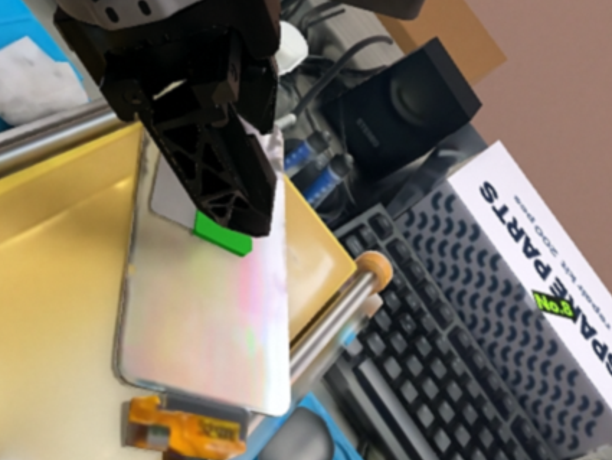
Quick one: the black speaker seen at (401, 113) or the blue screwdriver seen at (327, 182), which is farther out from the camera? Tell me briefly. It's the black speaker.
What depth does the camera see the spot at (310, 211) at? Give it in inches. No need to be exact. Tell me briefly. Somewhere near 14 inches.
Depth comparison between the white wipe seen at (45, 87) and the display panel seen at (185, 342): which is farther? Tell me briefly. It's the white wipe.
